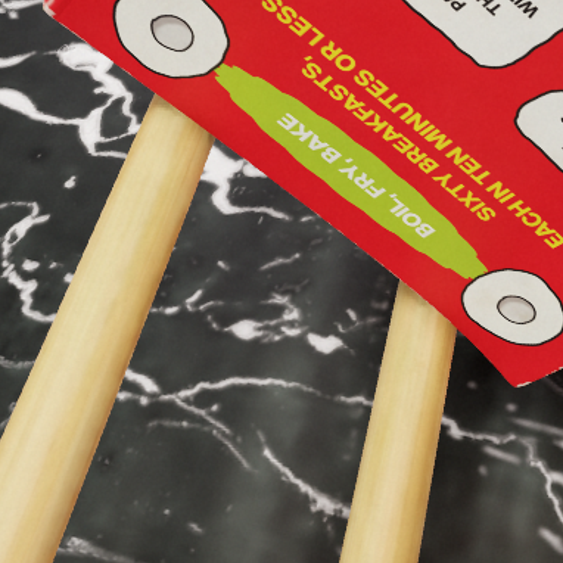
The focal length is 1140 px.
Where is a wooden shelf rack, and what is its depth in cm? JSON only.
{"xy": [92, 326], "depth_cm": 19.3}
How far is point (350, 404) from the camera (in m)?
0.29
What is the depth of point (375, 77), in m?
0.20
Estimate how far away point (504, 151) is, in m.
0.21
